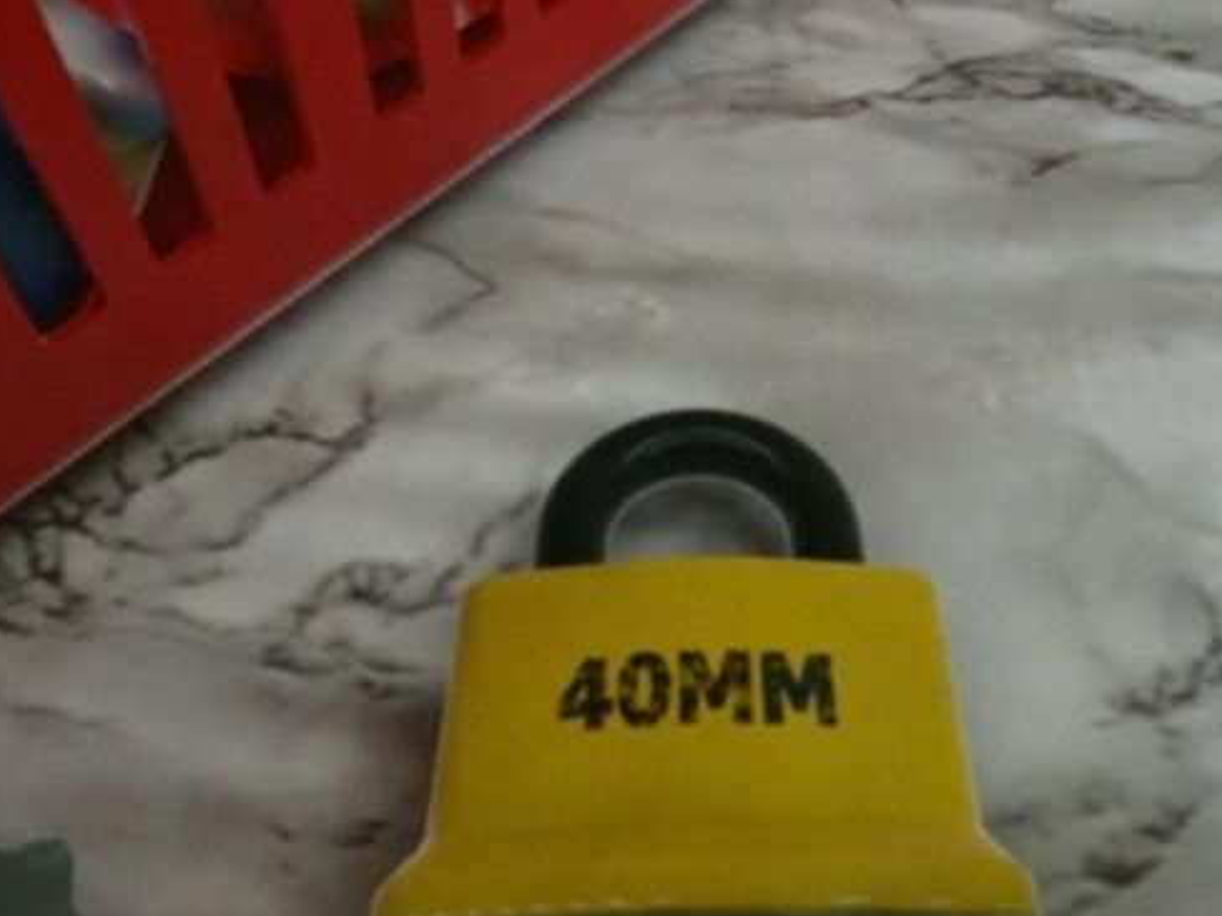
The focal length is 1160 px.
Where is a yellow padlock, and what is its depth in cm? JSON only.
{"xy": [618, 784], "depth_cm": 8.9}
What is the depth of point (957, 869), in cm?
8.4
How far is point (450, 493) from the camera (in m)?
0.139
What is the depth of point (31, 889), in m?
0.088
